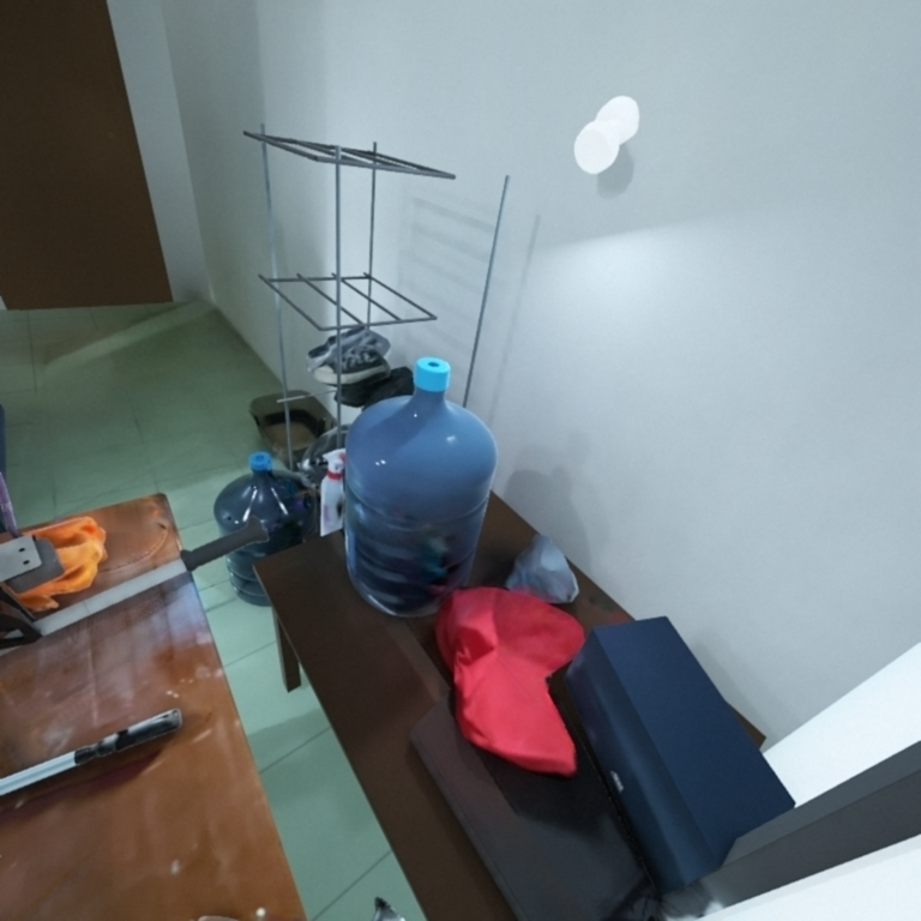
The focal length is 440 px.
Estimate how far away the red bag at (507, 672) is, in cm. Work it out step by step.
Actual size: about 29.0 cm
Edge pixels: (504, 761), (511, 591)
Apparent size = sqrt((511 - 504)^2 + (761 - 591)^2) = 170 px
Distance from the camera = focal length * actual size / apparent size = 440 * 29.0 / 170 = 75.1 cm
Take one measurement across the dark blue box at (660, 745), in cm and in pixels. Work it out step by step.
Actual size: about 21.6 cm
Edge pixels: (604, 773), (732, 711)
Apparent size = sqrt((732 - 604)^2 + (773 - 711)^2) = 142 px
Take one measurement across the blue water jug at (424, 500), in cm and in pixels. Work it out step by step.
Actual size: about 26.0 cm
Edge pixels: (345, 499), (487, 502)
Apparent size = sqrt((487 - 345)^2 + (502 - 499)^2) = 142 px
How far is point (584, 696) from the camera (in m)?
0.739
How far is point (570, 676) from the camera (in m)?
0.782
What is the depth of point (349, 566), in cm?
91.9
